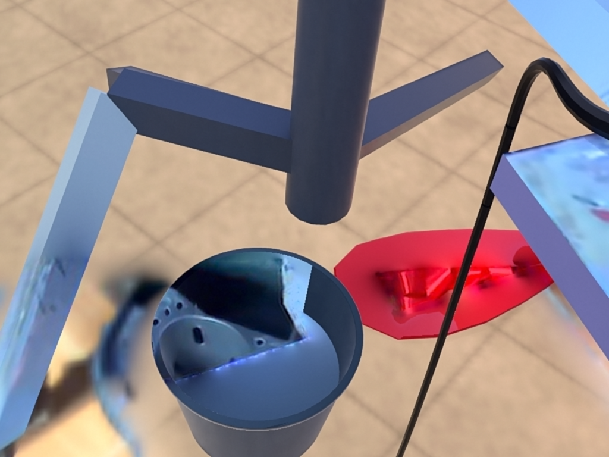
What depth would a depth sensor at the camera report for the spot at pixel <218, 331>, in centimeters? Number only. Answer: 113.5
How far does the black cord at pixel <587, 114> sit from the dark blue bucket at pixel <257, 346>, in centimeters? Number only. Answer: 90.4
Range to the black cord at pixel <587, 114>, in centimeters? Number only. Answer: 26.4
Tell me how far into the scene the spot at pixel <175, 388> sits, measured from the camera. Answer in centimeters. Number only. Answer: 94.5
Estimate depth: the spot at pixel <576, 17>. Answer in centimeters. Number only. Answer: 38.4
Estimate depth: the dark blue bucket at pixel <257, 346>. Answer in centimeters. Number only. Answer: 112.1
how much farther is the spot at pixel <452, 281> compared to the spot at pixel <319, 122>
Answer in centimeters. Number only. Answer: 44.7
What's the distance from my viewpoint to the spot at pixel <353, 373>, in centimeters? Number only. Answer: 97.7
